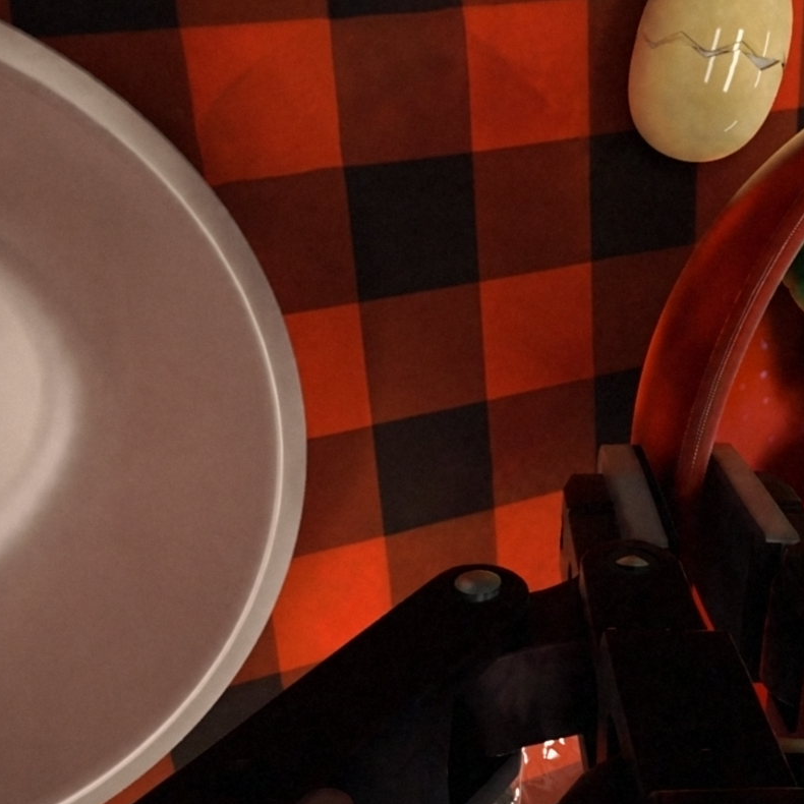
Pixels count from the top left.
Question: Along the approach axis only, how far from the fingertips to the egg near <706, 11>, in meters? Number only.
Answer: 0.145

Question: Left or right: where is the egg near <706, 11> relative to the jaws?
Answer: right

